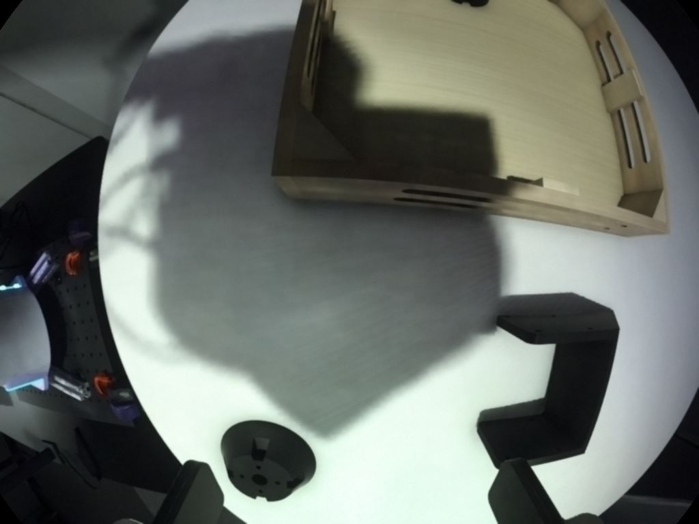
- What distance separates the light wooden tray @ (523, 81) from the camera?
A. 4.3 cm
B. 17.3 cm
C. 8.6 cm
- B. 17.3 cm
- What distance separates point (583, 40) from the camera?
A. 9.8 cm
B. 5.5 cm
C. 17.5 cm
- C. 17.5 cm
- What distance separates point (295, 488) from the camera?
A. 7.2 cm
B. 15.4 cm
- B. 15.4 cm
- What distance separates point (226, 186) from the camera?
A. 17.1 cm
B. 36.8 cm
- A. 17.1 cm
- What distance separates point (375, 497) from the camera?
A. 9.2 cm
B. 66.0 cm
C. 34.2 cm
D. 17.7 cm
- D. 17.7 cm
- What distance separates point (505, 147) from the camera?
A. 8.2 cm
B. 17.3 cm
- B. 17.3 cm
- please estimate depth for point (487, 11)
A. 9.5 cm
B. 30.9 cm
C. 17.2 cm
- C. 17.2 cm
- the depth at point (314, 506)?
A. 17.6 cm
B. 26.7 cm
- A. 17.6 cm
